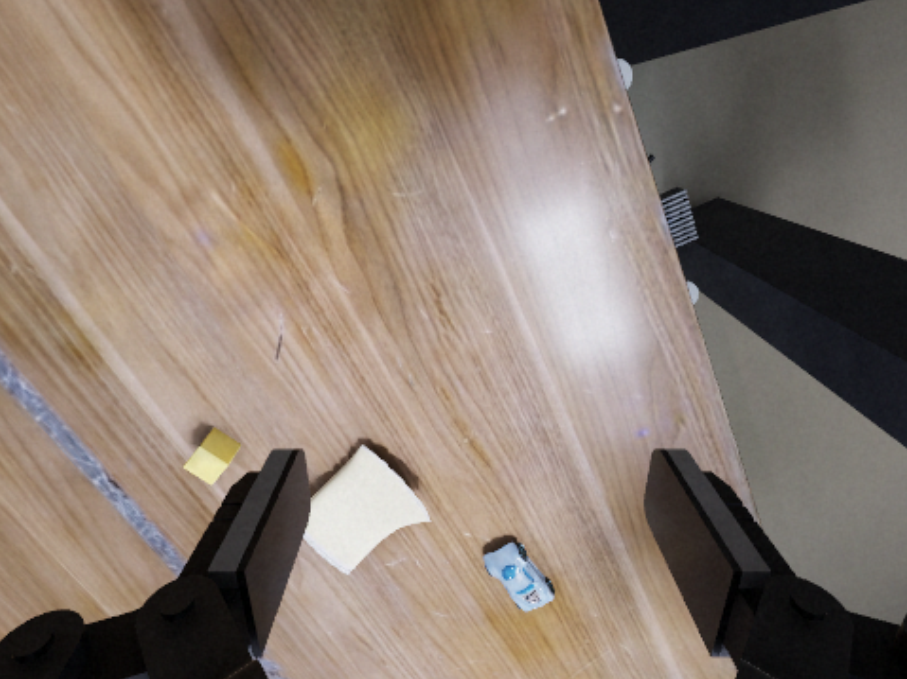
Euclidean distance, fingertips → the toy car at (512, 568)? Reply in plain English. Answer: That's about 33.0 centimeters.
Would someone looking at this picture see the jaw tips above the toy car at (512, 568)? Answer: Yes.
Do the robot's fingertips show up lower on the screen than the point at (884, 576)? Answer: No.
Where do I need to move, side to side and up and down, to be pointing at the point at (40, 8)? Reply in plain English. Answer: Move 24.4 centimeters left and 14.1 centimeters up to align with the point at (40, 8).
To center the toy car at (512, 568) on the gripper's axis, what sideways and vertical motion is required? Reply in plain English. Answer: The sideways and vertical offset from the gripper's axis to the toy car at (512, 568) is 4.2 centimeters right and 26.2 centimeters down.
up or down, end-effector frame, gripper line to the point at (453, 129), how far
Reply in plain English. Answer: You need 7.5 centimeters up.
